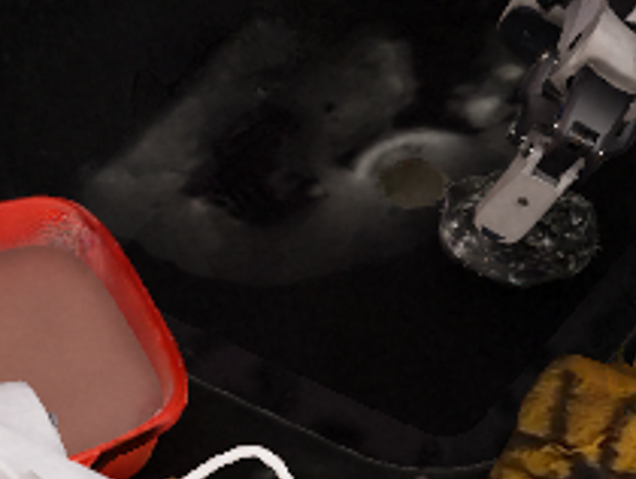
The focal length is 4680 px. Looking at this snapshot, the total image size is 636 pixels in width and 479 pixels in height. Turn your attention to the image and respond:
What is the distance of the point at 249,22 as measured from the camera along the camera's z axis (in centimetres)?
208.4

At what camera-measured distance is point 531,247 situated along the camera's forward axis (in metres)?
1.936

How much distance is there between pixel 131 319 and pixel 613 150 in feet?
0.704

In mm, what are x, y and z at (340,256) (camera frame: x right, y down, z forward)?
(10, 7, 1989)

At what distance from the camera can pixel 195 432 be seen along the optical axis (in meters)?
1.783

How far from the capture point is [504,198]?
187.6 cm

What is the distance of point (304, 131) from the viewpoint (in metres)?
2.043

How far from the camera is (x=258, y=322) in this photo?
1.962 metres

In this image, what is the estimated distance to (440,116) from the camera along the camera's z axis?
2.048 m

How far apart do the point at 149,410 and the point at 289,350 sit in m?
0.201

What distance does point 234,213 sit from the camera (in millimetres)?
2009

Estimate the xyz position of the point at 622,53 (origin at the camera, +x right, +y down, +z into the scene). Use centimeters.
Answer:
(11.9, -7.3, 182.6)

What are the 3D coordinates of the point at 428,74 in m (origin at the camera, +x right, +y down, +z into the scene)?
(0.049, -0.073, 2.067)

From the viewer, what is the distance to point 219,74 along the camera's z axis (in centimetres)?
206.5
